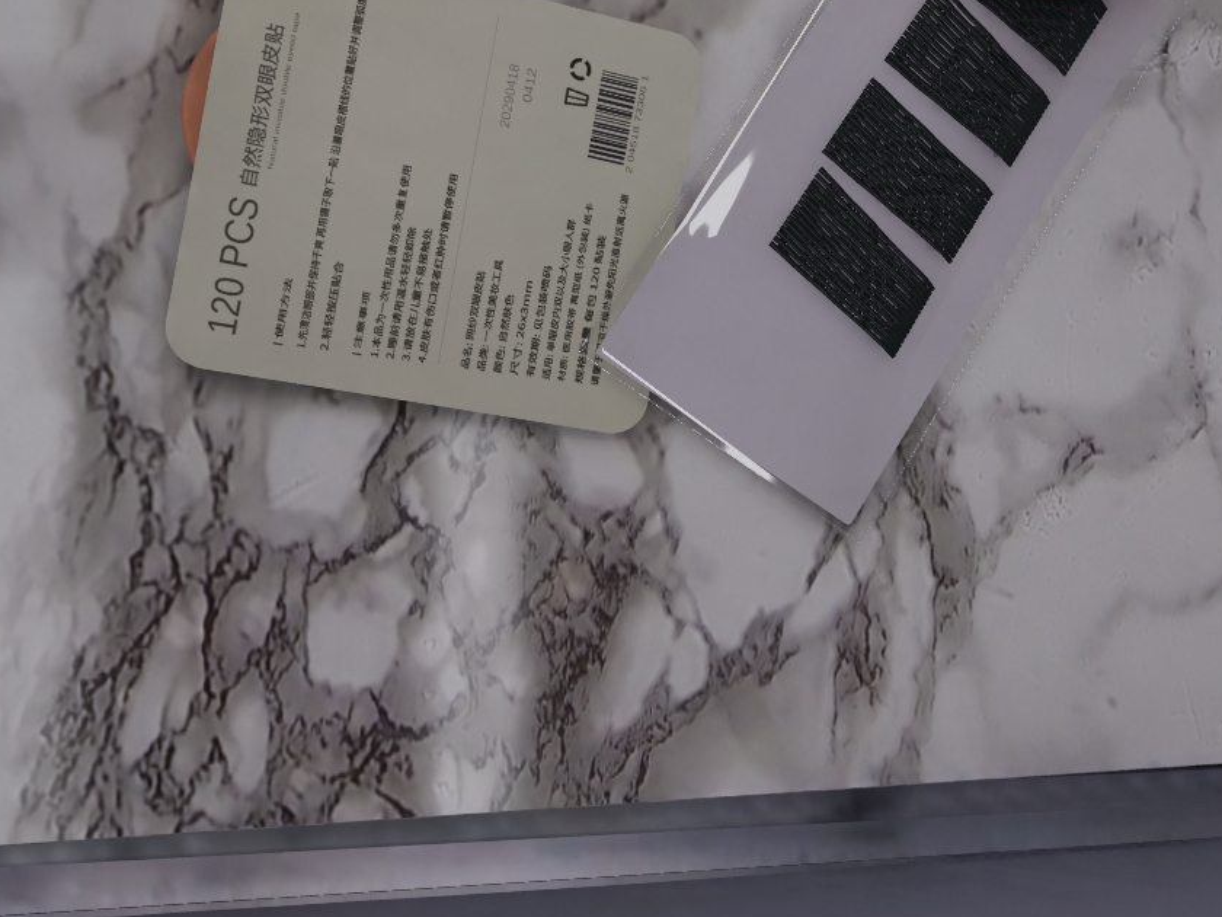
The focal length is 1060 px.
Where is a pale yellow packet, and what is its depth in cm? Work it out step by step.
Pixel: (472, 210)
Edge pixels: (197, 142), (664, 220)
Span in the image = sqrt((664 - 197)^2 + (220 - 142)^2) = 473 px
Physical span: about 10.7 cm
Depth = focal length * physical span / span in the image = 1060 * 10.7 / 473 = 24.0 cm
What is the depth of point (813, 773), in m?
0.268
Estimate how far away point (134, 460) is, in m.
0.239
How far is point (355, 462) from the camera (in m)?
0.247
